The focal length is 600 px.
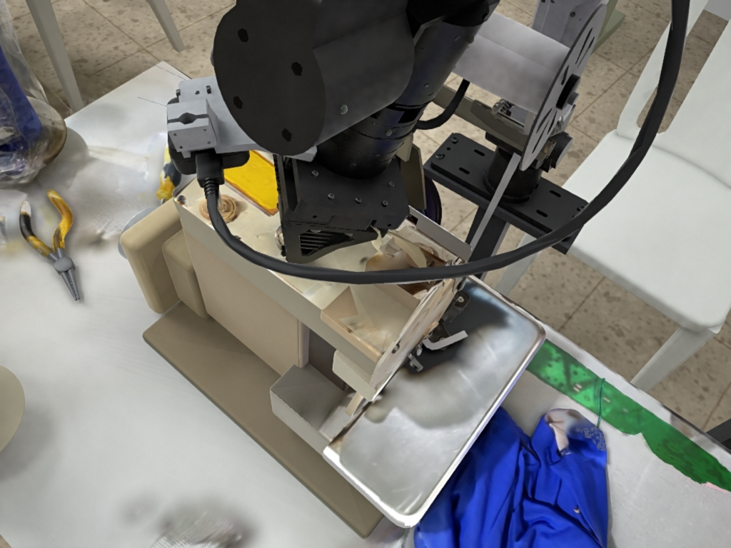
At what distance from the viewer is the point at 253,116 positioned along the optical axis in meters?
0.24

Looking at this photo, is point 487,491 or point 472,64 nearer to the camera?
point 472,64

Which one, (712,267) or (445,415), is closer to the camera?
(445,415)

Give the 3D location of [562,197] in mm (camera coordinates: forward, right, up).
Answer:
(753, 246, 96)

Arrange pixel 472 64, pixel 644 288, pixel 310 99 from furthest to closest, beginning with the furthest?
pixel 644 288 > pixel 472 64 > pixel 310 99

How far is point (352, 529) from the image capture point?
0.54 metres

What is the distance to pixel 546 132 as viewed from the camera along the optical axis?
346 millimetres

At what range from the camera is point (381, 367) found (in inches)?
15.40

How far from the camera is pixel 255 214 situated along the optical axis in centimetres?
43.7

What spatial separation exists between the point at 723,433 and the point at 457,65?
76.7cm

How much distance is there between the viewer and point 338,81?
21.2 centimetres

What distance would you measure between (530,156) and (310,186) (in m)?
0.12

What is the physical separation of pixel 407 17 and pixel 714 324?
109.3cm

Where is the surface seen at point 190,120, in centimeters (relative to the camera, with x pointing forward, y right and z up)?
(29.2, -8.5, 7.5)

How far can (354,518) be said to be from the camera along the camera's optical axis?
1.746 feet

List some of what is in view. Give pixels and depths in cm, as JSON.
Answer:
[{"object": "yellow handled pliers", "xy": [61, 265], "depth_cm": 64.3}]

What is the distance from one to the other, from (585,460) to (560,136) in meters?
0.33

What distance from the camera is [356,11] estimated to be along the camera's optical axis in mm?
211
